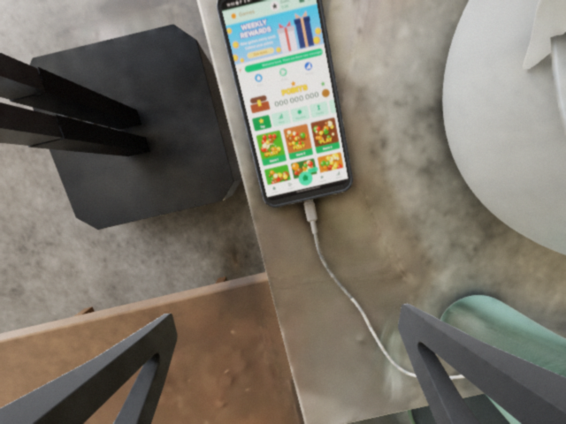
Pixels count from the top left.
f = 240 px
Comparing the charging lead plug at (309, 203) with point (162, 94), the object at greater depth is point (162, 94).
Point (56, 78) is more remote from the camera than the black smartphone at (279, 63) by 13.1 inches.
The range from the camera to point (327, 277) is 9.1 inches.
